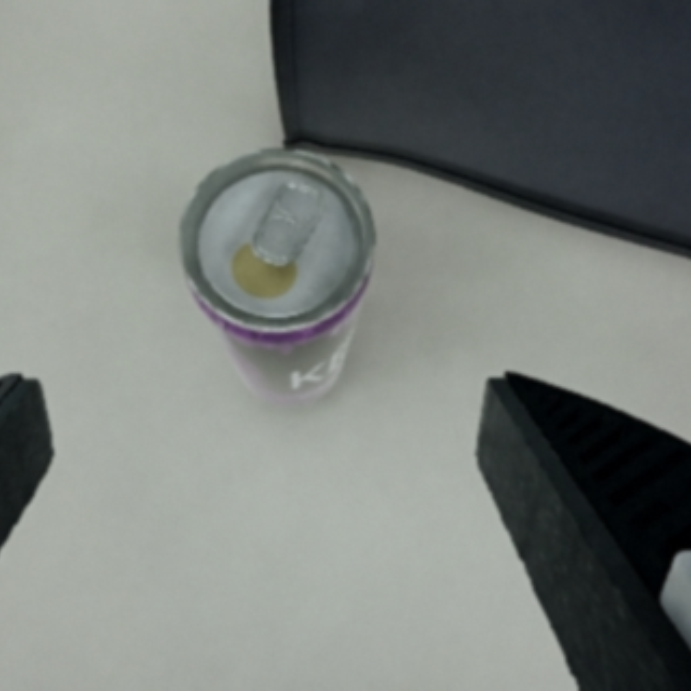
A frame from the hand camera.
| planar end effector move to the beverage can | 0.3 inches left, then 1.1 inches up |
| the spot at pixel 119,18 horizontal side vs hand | Left |
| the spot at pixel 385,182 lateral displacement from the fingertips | 2.3 inches right |
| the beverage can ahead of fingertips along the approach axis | 1.9 inches |
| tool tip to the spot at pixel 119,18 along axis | 11.9 inches |
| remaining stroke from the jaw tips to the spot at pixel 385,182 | 9.0 inches |
